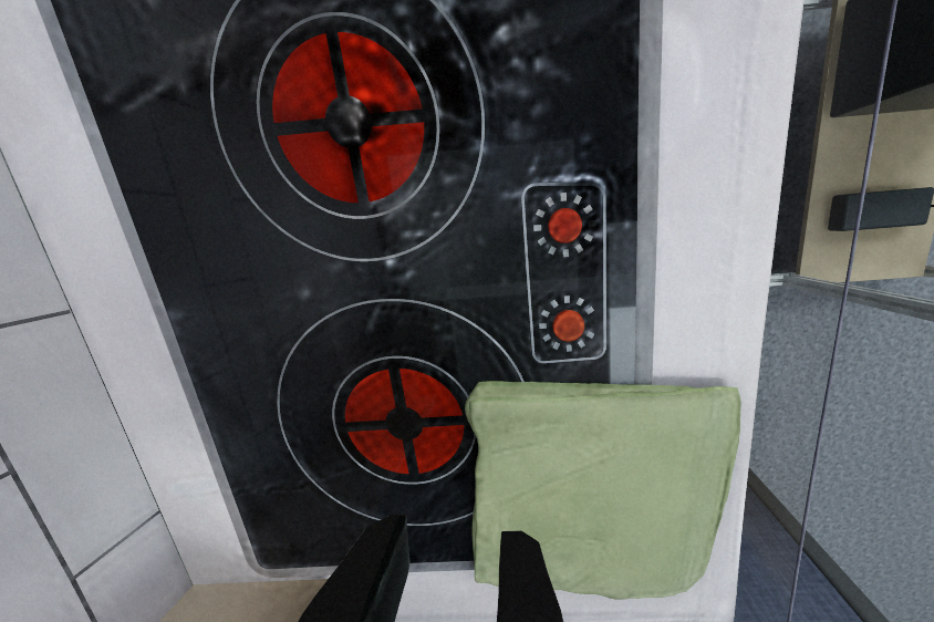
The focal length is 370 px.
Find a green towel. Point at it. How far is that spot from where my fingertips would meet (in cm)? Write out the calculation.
Where the fingertips would meet: at (457, 554), depth ≈ 12.2 cm
Green towel: at (655, 496), depth ≈ 15.6 cm
Forward = object depth - fingertip depth = 15.6 - 12.2 = 3.4 cm
Right of the fingertips ≈ 7.8 cm
Down from the fingertips ≈ -0.4 cm
Distance = √(forward² + right² + down²) = √(3.4² + 7.8² + (-0.4)²) = 8.5 cm
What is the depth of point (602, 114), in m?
0.121
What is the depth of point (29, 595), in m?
0.132
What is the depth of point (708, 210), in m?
0.133
